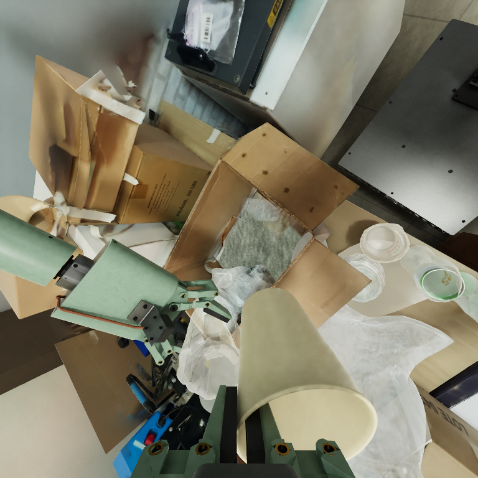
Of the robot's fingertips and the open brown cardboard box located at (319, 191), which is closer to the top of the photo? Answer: The open brown cardboard box located at (319, 191)
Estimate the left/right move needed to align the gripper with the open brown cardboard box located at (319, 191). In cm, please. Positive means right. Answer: 15.2
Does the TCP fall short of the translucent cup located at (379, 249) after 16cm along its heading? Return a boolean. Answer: True
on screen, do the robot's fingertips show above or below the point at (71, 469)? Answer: Above
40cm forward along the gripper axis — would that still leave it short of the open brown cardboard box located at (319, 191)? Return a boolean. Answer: False
